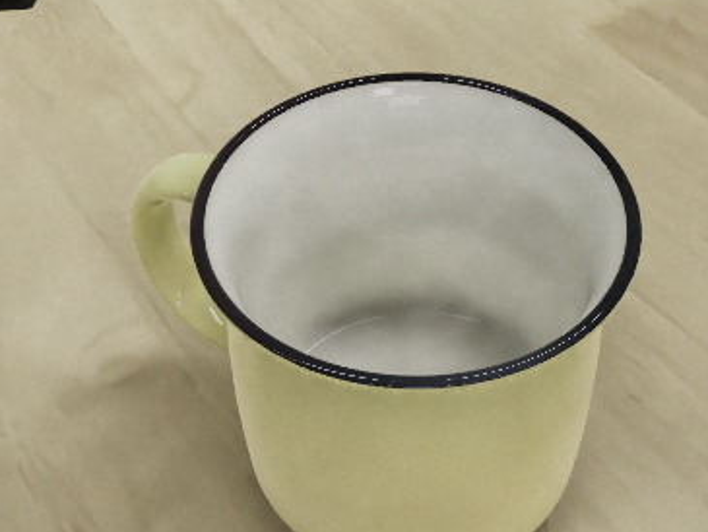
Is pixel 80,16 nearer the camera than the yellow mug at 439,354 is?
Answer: No.
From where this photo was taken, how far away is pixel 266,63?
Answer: Roughly 42.9 cm.
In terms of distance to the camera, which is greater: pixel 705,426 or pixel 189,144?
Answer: Pixel 189,144.
